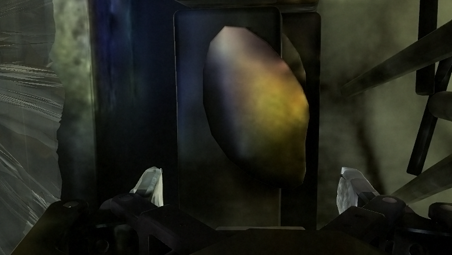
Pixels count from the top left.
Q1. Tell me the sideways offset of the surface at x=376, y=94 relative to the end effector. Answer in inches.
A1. 4.0 inches right

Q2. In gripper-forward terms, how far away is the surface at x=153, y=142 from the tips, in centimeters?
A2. approx. 3.1 centimeters

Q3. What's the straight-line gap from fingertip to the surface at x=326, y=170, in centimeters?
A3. approx. 12.6 centimeters

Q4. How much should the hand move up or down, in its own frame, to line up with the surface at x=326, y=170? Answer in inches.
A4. 1.1 inches down

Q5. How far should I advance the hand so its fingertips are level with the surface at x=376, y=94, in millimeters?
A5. approx. 99 millimeters

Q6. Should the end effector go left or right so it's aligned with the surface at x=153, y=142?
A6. left

